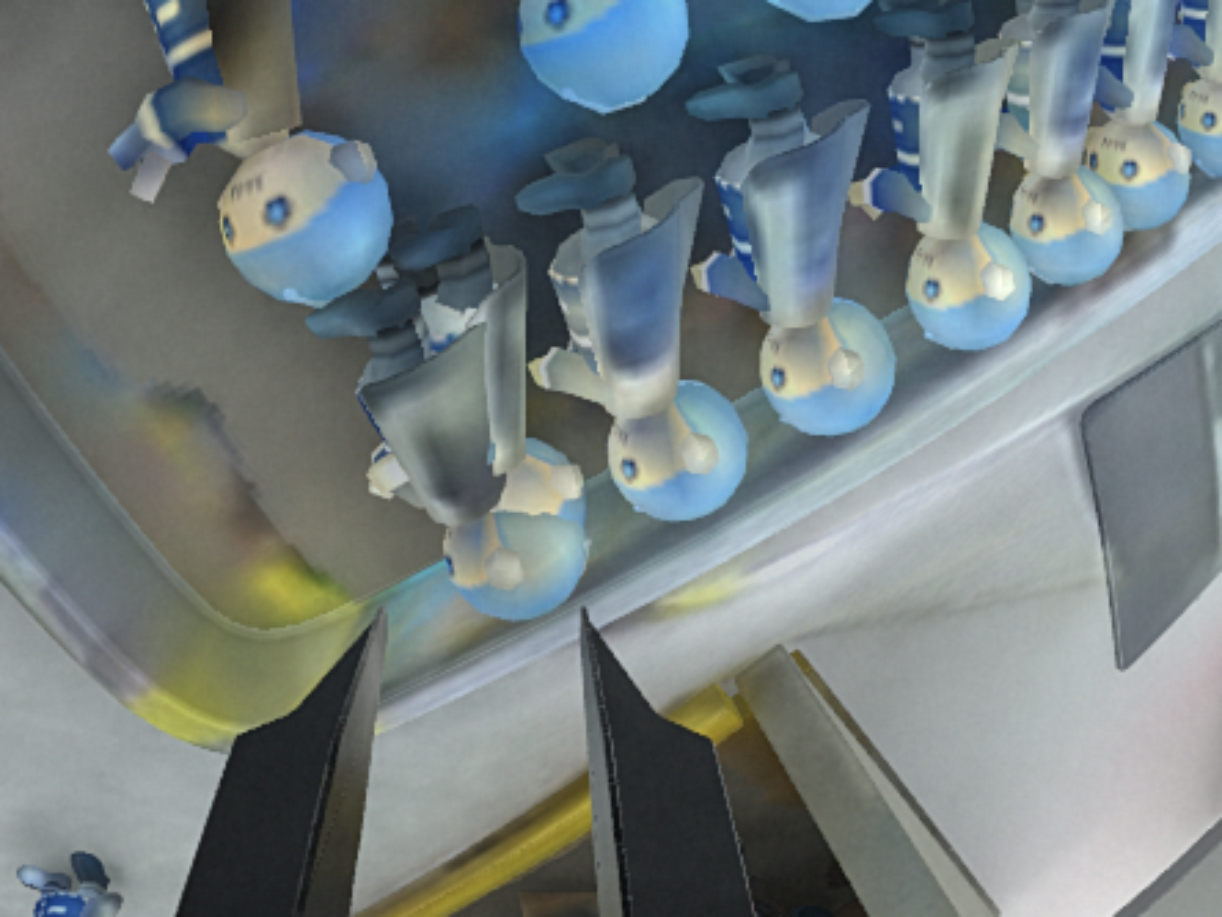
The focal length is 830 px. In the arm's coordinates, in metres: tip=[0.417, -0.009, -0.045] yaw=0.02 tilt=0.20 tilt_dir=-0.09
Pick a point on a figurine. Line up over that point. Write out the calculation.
Figurine: at (529, 466)
Spot straight below the gripper: (468, 568)
Offset right in the image ≈ 0.012 m
Offset up in the image ≈ 0.013 m
Image right, in the arm's axes = (cos(yaw), sin(yaw)) = (cos(0.02), sin(0.02)) = (1.000, 0.020)
Image up, in the arm's axes = (-sin(yaw), cos(yaw)) = (-0.020, 1.000)
Move = offset right × image right + offset up × image up = 0.012 × (1.000, 0.020) + 0.013 × (-0.020, 1.000) = (0.012, 0.013) m
Goal = tip + move = (0.417, -0.009) + (0.012, 0.013) = (0.429, 0.004) m
Length of the move = √(0.012² + 0.013²) = 0.018 m
Lined up already (within 0.02 m)? 0.018 < 0.02, so yes
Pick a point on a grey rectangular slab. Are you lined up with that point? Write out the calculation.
Grey rectangular slab: at (1184, 516)
Spot straight below the gripper: (468, 568)
Offset right in the image ≈ 0.246 m
Offset up in the image ≈ -0.045 m, after correcting for the viewing angle (in raw pixels, the point is above the landing spot)
Image right, in the arm's axes = (cos(yaw), sin(yaw)) = (cos(0.02), sin(0.02)) = (1.000, 0.020)
Image up, in the arm's axes = (-sin(yaw), cos(yaw)) = (-0.020, 1.000)
Move = offset right × image right + offset up × image up = 0.246 × (1.000, 0.020) + (-0.045) × (-0.020, 1.000) = (0.247, -0.040) m
Goal = tip + move = (0.417, -0.009) + (0.247, -0.040) = (0.664, -0.049) m
Length of the move = √(0.247² + (-0.040)²) = 0.250 m
Lined up (within 0.02 m)? 0.250 ≥ 0.02, so no
